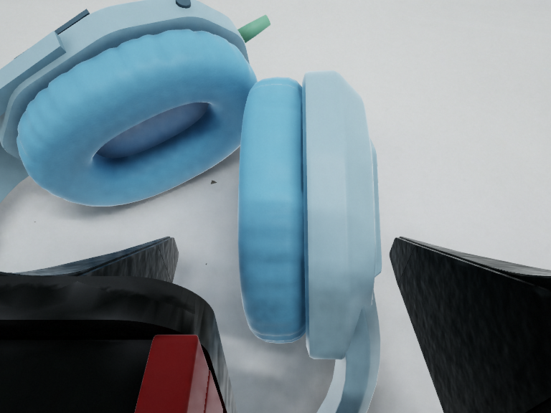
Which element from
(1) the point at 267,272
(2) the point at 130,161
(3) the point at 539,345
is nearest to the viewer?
(3) the point at 539,345

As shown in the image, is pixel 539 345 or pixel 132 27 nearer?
pixel 539 345

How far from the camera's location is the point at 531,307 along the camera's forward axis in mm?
70

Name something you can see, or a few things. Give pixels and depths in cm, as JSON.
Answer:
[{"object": "light blue headphones", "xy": [103, 101], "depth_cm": 12.0}]

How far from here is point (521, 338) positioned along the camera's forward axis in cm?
7.3

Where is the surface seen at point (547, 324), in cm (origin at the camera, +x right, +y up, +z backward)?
(5.1, -2.2, -6.7)

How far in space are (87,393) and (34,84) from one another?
0.140 metres

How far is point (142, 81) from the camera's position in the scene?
0.397 feet

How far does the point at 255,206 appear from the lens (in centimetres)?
10.5

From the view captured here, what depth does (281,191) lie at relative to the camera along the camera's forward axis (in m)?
0.104

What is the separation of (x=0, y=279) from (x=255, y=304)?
9.0cm

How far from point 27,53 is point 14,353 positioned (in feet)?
0.457

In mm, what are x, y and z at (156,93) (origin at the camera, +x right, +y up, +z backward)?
(-42, 40, -127)

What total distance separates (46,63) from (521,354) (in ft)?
0.528

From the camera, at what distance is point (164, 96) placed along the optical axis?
130 mm

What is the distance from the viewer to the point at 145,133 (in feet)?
0.555

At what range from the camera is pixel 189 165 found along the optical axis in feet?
0.603
